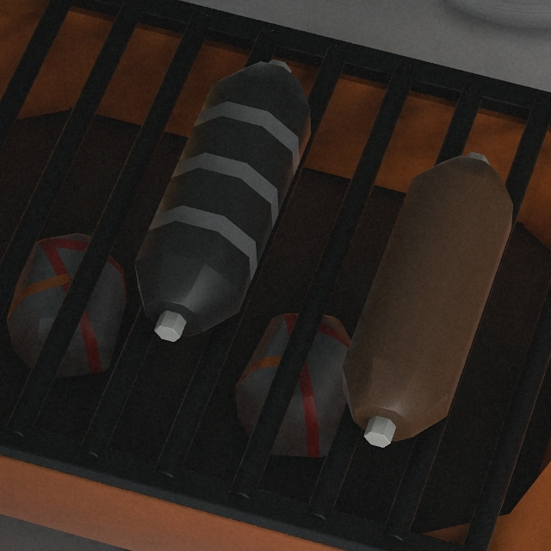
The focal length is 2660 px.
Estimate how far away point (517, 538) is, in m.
0.532
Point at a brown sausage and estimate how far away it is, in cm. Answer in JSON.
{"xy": [423, 286], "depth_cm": 53.4}
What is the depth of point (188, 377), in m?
0.586
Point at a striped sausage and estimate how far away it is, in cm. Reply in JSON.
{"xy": [260, 156], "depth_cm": 55.3}
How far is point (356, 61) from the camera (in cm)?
59.2
